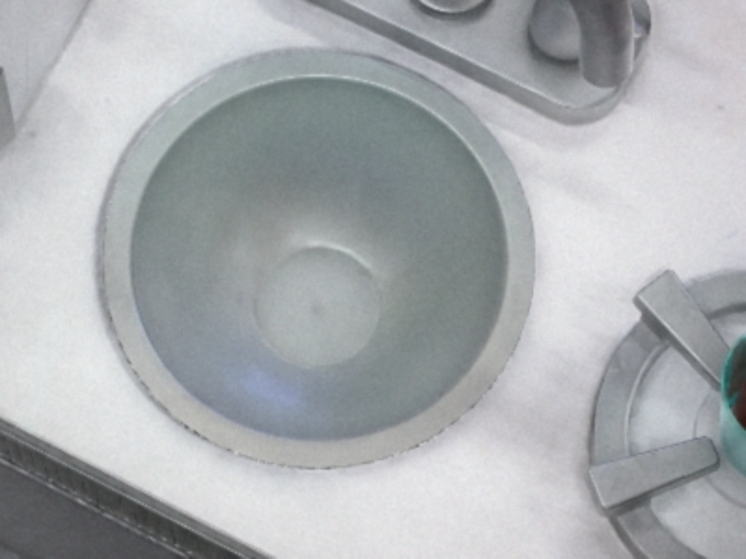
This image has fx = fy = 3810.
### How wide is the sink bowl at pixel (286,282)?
Something like 0.5 feet.

